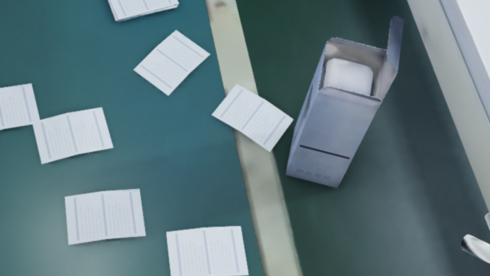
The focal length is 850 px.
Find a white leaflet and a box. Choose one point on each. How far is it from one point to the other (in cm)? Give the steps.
White leaflet: pixel (124, 206), depth ≈ 95.7 cm
Box: pixel (323, 132), depth ≈ 91.7 cm
Offset across the image ≈ 23.5 cm
Depth offset = 95.7 − 91.7 = 4.0 cm
Total distance = √(offset across the image² + depth offset²) = √(23.5² + 4.0²) = 23.8 cm
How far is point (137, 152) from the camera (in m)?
1.003
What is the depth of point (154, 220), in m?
0.955
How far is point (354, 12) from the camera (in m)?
1.167
